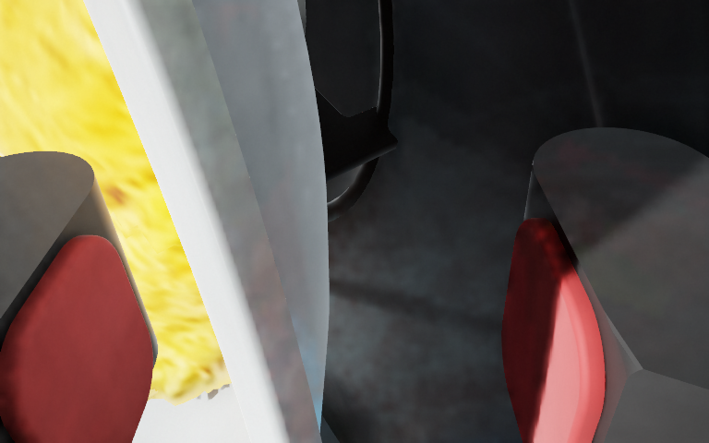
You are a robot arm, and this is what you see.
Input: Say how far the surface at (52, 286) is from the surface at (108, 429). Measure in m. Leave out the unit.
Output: 0.026
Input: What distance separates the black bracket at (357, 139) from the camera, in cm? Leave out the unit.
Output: 17.5
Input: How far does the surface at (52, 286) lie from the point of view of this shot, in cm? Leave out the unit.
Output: 7.2
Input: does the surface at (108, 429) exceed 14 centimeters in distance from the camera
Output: nope
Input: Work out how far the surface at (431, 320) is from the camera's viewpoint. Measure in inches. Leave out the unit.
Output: 7.9
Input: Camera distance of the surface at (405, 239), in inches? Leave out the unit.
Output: 7.7
